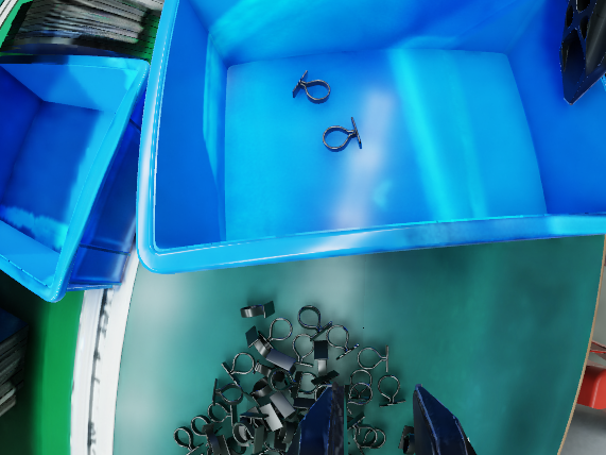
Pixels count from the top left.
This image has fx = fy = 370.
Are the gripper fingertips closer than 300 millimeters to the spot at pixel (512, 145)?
yes
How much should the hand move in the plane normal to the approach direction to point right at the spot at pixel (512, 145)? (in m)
The gripper should go 0.076 meters right and 0.055 meters up.
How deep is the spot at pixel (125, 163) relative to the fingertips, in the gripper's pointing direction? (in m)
Around 0.101 meters to go.
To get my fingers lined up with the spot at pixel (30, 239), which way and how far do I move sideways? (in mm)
Approximately 248 millimeters left.
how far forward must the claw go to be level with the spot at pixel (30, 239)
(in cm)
10.7 centimeters from the fingertips.
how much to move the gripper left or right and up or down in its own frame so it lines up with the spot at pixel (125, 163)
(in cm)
To center the spot at pixel (125, 163) on the tool axis, the gripper moves 13.2 centimeters left and 5.1 centimeters up.
